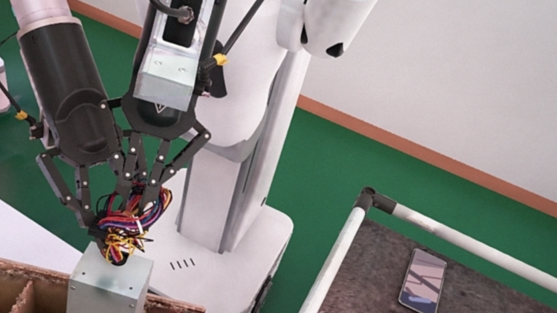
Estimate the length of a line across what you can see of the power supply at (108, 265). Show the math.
True size: about 8.6 cm
Edges: (80, 258), (150, 276)
Size in the image = sqrt((150 - 80)^2 + (276 - 258)^2) = 72 px
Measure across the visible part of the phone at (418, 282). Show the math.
True size: about 7.8 cm
Edges: (405, 278), (441, 289)
Size in the image = sqrt((441 - 405)^2 + (289 - 278)^2) = 38 px
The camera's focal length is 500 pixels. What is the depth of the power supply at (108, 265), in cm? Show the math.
Distance = focal length * true size / size in the image = 500 * 8.6 / 72 = 59.7 cm
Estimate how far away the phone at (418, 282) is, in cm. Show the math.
Distance = focal length * true size / size in the image = 500 * 7.8 / 38 = 102.6 cm
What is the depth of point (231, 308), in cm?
149.8
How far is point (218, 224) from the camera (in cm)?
155.1
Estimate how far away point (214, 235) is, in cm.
158.9
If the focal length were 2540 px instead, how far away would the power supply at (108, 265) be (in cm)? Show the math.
Distance = focal length * true size / size in the image = 2540 * 8.6 / 72 = 303.4 cm
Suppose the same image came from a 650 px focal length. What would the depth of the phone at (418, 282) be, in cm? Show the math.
Distance = focal length * true size / size in the image = 650 * 7.8 / 38 = 133.4 cm
